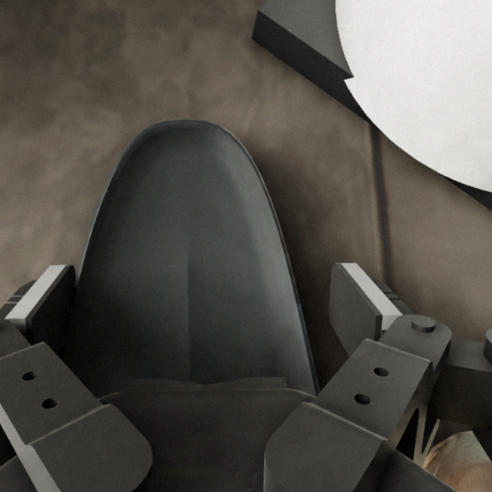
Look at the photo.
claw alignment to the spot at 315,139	right 5 centimeters, then up 4 centimeters
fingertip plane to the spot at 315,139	5 centimeters
